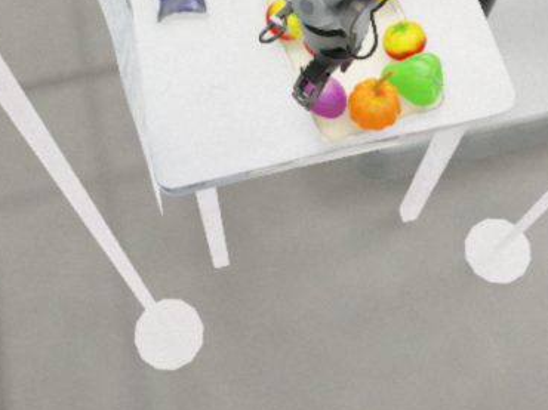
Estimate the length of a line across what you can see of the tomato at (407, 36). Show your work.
True size ≈ 7.0 cm
Edges: (383, 48), (423, 30)
Apparent size = √((423 - 383)² + (48 - 30)²) = 44 px
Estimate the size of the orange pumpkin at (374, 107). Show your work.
True size ≈ 8.5 cm
Edges: (367, 78), (380, 130)
Apparent size = √((380 - 367)² + (130 - 78)²) = 54 px
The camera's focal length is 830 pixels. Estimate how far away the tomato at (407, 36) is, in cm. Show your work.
Depth = focal length × true size / apparent size = 830 × 7.0 / 44 = 132.0 cm
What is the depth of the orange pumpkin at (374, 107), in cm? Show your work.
Depth = focal length × true size / apparent size = 830 × 8.5 / 54 = 130.6 cm
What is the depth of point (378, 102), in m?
1.29
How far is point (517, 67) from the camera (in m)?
1.93
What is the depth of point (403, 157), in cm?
188.0
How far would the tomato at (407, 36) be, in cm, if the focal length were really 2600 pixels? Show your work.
Depth = focal length × true size / apparent size = 2600 × 7.0 / 44 = 413.6 cm
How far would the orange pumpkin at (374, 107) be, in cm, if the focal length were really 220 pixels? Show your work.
Depth = focal length × true size / apparent size = 220 × 8.5 / 54 = 34.6 cm
